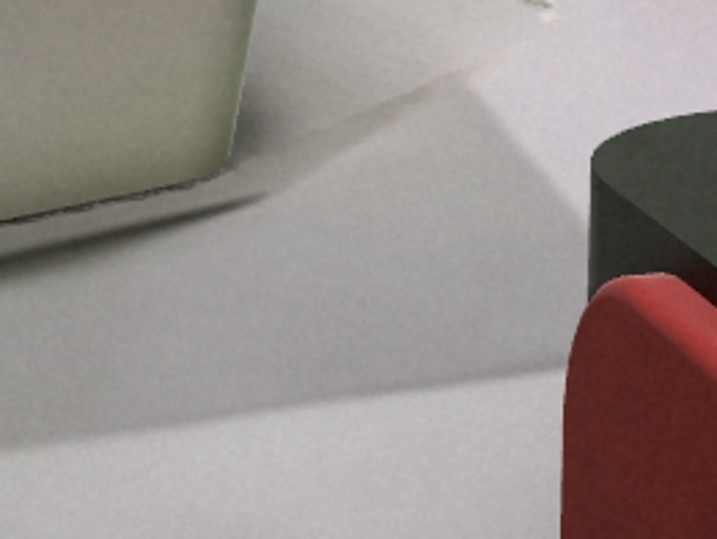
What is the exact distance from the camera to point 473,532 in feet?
0.594

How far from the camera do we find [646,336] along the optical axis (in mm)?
103

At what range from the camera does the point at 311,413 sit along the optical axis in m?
0.194

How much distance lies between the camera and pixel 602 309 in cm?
10.8

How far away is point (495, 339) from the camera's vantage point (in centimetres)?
20.3

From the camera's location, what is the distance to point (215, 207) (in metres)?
0.221

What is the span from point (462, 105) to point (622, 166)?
0.123 metres

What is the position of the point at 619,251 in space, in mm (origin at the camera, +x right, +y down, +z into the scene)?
(12, -1, 113)

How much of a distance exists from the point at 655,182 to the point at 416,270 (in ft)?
0.325

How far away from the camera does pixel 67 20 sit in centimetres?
20.9

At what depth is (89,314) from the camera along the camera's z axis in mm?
206

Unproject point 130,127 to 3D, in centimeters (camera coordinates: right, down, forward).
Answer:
(-2.0, -1.2, 21.8)

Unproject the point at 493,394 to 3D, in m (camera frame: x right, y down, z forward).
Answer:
(0.010, 0.010, 0.196)

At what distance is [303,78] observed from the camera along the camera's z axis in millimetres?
244

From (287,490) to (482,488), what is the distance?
0.56 inches
